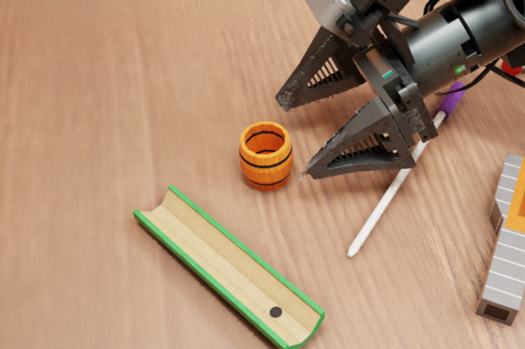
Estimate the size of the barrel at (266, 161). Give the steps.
Actual size ~ 5.7 cm
Endpoints: (266, 121), (266, 190)
Size in pixels = 190 - 121 = 69 px
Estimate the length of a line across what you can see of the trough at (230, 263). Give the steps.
Actual size ~ 3.9 cm
Endpoints: (210, 286), (247, 246)
Size in pixels = sqrt((247 - 210)**2 + (286 - 246)**2) = 54 px
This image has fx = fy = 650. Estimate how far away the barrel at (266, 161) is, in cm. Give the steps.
Distance = focal length * actual size / size in pixels = 650 * 5.7 / 69 = 53.7 cm
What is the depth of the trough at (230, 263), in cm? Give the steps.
Distance = focal length * actual size / size in pixels = 650 * 3.9 / 54 = 46.9 cm
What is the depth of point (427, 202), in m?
0.533
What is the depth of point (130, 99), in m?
0.604
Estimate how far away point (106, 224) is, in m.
0.517
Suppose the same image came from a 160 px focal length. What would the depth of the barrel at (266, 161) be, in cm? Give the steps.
Distance = focal length * actual size / size in pixels = 160 * 5.7 / 69 = 13.2 cm
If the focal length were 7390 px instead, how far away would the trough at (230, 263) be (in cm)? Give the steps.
Distance = focal length * actual size / size in pixels = 7390 * 3.9 / 54 = 533.7 cm
